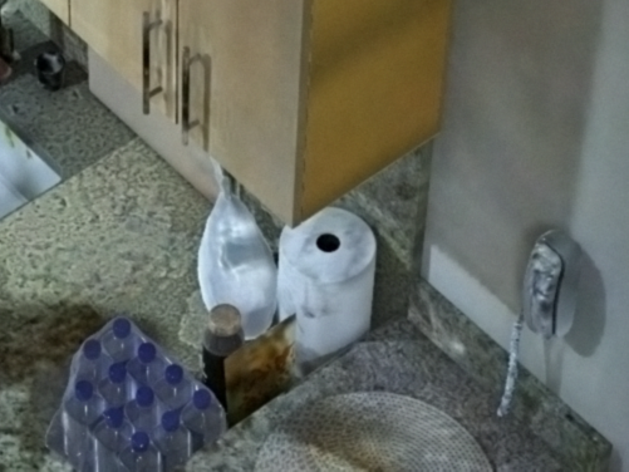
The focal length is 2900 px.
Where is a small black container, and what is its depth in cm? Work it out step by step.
Location: (45, 64)
Endpoints: (49, 51), (49, 91)
Size in pixels = 91 - 51 = 40 px
Actual size: about 7.5 cm
Depth = focal length * actual size / size in pixels = 2900 * 7.5 / 40 = 543.8 cm
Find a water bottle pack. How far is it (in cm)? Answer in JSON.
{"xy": [113, 386], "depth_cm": 476.2}
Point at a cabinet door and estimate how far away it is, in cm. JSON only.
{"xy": [224, 21], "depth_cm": 432.2}
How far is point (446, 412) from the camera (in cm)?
479.8
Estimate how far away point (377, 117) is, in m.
4.437
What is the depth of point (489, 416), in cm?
479.2
